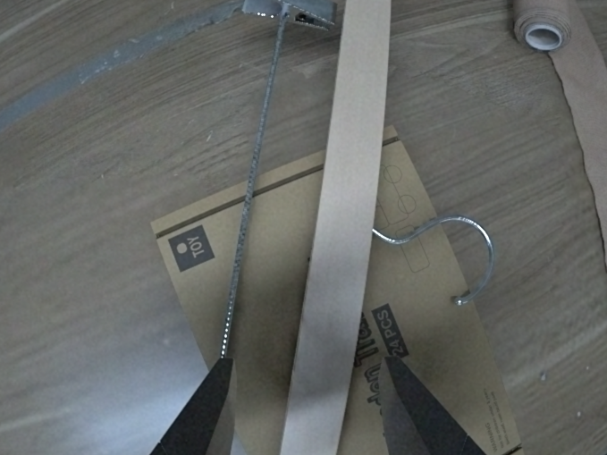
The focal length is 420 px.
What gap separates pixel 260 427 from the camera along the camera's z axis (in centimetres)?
19.7

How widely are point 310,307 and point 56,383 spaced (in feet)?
0.664

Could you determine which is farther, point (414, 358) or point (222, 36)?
point (222, 36)

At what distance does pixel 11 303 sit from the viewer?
0.855ft

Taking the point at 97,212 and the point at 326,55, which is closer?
the point at 97,212

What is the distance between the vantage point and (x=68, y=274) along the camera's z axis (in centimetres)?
26.7

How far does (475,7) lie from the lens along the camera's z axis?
32.7 centimetres

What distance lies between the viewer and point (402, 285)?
0.703ft

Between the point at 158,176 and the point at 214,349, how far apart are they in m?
0.139

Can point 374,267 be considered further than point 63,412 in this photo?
No

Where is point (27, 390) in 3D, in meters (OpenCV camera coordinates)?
(-0.206, 0.118, 0.249)

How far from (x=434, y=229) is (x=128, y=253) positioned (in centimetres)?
19.9

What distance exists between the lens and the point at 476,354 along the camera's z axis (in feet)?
0.687

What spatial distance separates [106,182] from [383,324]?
214 mm

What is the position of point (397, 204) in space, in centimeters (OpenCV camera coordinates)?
(5.0, -1.3, 22.2)

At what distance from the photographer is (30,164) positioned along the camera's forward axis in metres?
0.281

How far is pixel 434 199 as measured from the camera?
0.290m
